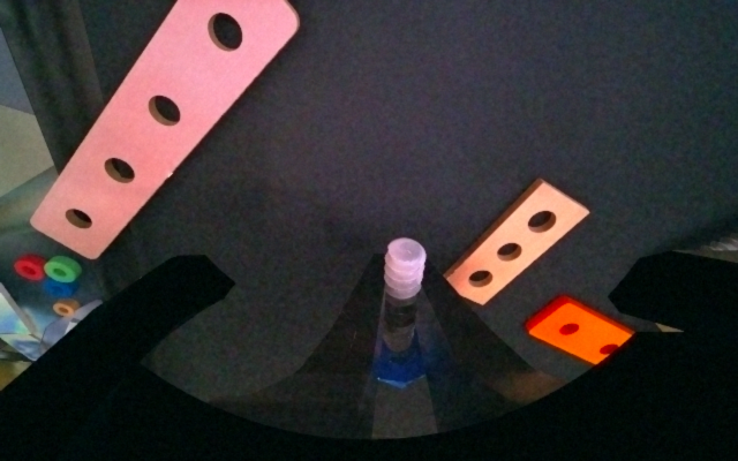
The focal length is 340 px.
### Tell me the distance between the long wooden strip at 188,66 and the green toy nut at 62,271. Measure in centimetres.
About 51.8 cm, straight-line.

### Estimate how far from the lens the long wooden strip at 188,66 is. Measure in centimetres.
The long wooden strip at 188,66 sits about 11.6 cm away.

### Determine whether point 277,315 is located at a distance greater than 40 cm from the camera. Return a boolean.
False

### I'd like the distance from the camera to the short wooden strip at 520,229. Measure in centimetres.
Around 15.7 cm.

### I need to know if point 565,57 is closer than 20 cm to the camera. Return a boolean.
True

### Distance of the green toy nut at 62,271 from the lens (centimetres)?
That's 47.2 cm.

